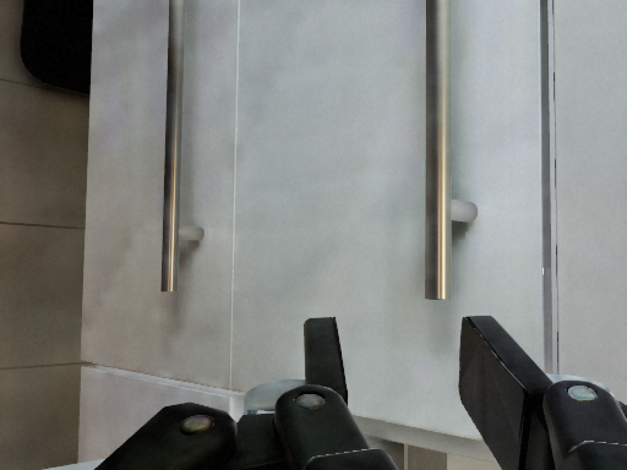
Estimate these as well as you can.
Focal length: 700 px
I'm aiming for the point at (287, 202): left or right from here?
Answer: For the point at (287, 202), it's left.
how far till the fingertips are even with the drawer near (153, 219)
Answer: Something like 417 mm.
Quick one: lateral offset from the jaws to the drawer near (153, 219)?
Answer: Estimate: 128 mm to the left.
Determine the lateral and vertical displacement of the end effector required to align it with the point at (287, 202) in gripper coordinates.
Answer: The sideways and vertical offset from the gripper's axis to the point at (287, 202) is 20 mm to the left and 30 mm down.
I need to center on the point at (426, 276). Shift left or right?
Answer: Right, no doubt.
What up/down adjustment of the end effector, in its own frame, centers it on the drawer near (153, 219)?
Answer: It's 71 mm down.
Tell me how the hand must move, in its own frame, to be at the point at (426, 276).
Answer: Shift 43 mm to the right, 36 mm down and 159 mm forward.
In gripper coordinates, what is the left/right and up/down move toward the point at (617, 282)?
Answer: Aligning the claw with the point at (617, 282) in the tool frame takes 115 mm to the right and 26 mm down.
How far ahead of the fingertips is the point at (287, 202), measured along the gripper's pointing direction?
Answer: 296 mm more.
